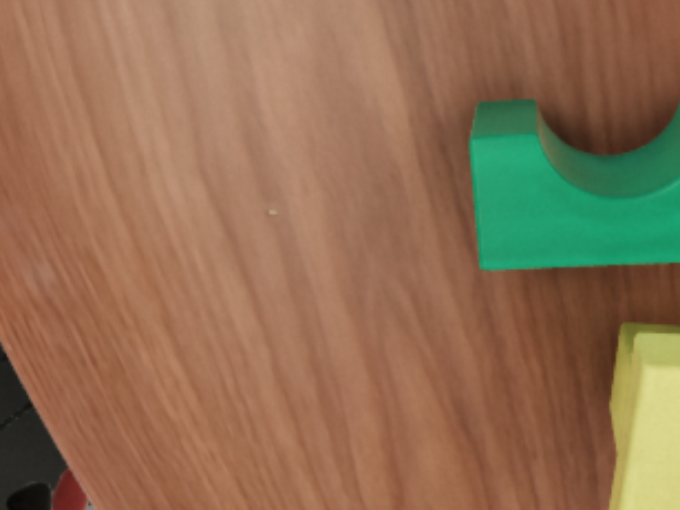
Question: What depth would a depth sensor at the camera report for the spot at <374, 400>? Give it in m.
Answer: 0.226 metres

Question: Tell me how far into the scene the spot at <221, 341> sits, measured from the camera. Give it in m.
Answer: 0.226 metres

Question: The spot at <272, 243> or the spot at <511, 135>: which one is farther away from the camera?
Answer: the spot at <272, 243>

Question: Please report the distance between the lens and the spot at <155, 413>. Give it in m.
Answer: 0.244 metres

